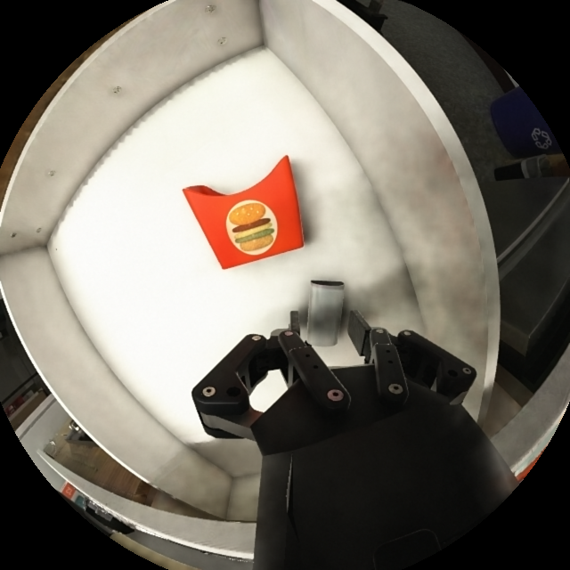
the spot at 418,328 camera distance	18.2 centimetres.
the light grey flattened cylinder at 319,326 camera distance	16.4 centimetres.
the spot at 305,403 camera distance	7.3 centimetres.
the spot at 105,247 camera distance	16.1 centimetres.
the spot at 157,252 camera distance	16.4 centimetres.
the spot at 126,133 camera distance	13.0 centimetres.
